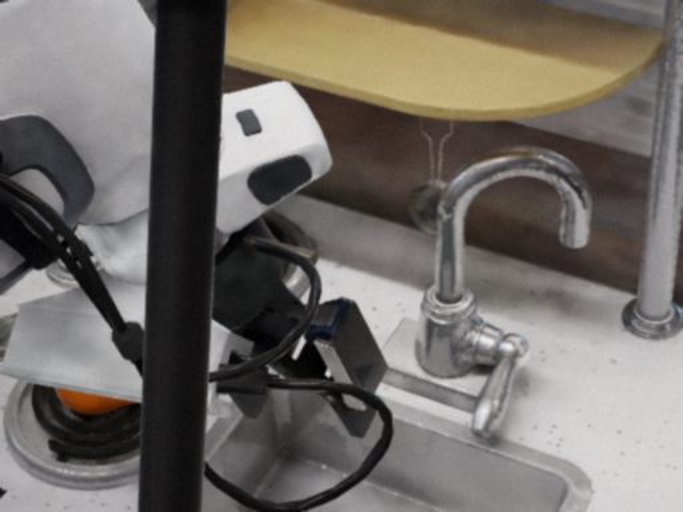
Report the point-to-point distance between the hanging round utensil at (426, 192) and the faucet at (468, 175). (in cm) Tell me briefly.
It comes to 13.9 centimetres.
need distance the tap lever at (496, 351) to the point at (584, 260)
(in cm) Tell me briefly.
~14.6 centimetres
Depth reading at the faucet at (468, 175) in cm? Tell me briefly.
Close to 100.4 centimetres.
